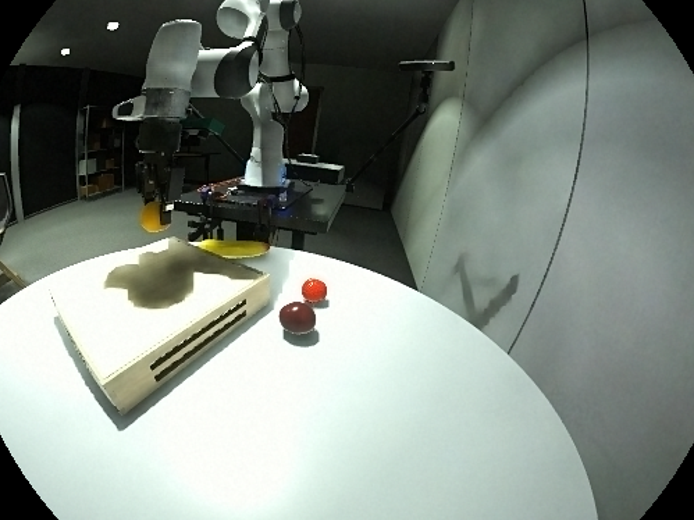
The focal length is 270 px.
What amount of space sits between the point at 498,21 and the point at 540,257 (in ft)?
4.29

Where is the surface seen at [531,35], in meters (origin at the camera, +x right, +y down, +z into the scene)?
(0.750, -0.913, 0.631)

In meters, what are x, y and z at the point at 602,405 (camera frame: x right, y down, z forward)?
(0.547, 0.313, 0.327)

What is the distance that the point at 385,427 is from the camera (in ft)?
0.83

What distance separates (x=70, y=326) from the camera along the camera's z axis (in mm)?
203

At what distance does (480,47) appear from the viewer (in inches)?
45.32

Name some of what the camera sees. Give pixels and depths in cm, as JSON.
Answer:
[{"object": "wooden box", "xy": [125, 313], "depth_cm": 26.0}, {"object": "orange fruit", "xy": [149, 213], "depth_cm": 36.1}, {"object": "dark red plum", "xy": [302, 313], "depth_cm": 35.7}]

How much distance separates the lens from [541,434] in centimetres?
23.0

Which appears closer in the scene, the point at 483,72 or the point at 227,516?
the point at 227,516

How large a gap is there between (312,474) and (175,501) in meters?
0.13

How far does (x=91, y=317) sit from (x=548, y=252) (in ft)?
3.38

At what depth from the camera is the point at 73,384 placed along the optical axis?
0.592 feet

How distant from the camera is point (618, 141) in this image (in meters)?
0.36

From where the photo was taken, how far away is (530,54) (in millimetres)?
676

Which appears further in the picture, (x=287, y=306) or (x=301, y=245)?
(x=301, y=245)

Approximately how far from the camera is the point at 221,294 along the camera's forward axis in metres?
0.35

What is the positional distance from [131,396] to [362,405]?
26.2 centimetres

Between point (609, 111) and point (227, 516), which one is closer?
point (227, 516)
